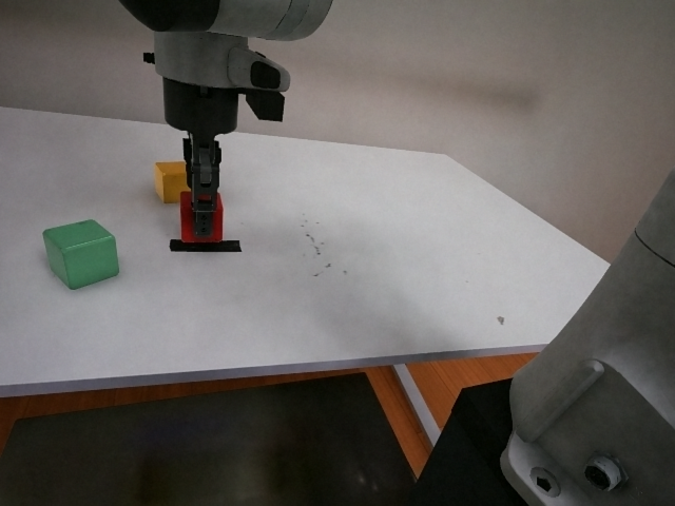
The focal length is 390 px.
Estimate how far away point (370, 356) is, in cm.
37.9
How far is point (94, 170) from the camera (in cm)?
63.0
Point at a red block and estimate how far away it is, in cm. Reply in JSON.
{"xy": [218, 216], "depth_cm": 46.3}
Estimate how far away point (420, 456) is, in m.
1.15
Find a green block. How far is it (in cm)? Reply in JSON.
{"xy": [82, 249], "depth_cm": 37.2}
